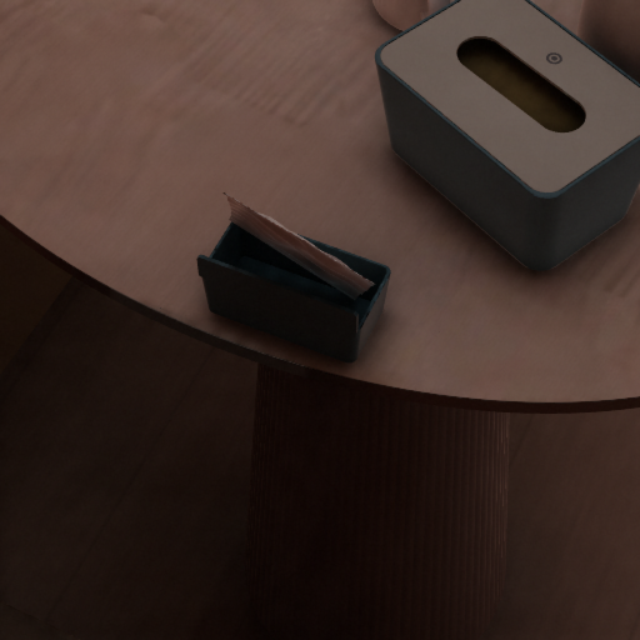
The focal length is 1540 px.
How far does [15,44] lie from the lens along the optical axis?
1127 mm

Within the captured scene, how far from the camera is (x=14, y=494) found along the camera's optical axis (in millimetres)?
1768

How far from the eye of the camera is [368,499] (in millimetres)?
1365

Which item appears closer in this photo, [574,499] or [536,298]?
[536,298]

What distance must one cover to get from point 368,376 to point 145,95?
286mm

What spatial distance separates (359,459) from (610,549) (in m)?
0.515

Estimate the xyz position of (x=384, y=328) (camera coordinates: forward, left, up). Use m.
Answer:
(0.976, -0.041, -0.005)

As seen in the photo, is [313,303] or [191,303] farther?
[191,303]

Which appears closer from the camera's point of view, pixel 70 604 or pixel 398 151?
pixel 398 151

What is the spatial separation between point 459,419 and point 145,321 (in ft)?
2.292

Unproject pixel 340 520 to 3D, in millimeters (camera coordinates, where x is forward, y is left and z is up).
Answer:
(1402, -19, -183)

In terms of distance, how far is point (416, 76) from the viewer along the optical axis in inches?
38.55

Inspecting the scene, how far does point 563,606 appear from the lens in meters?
1.681

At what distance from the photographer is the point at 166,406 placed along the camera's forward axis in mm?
1836

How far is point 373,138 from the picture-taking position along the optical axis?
107.1 cm

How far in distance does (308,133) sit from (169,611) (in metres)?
0.772

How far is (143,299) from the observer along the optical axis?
3.251 ft
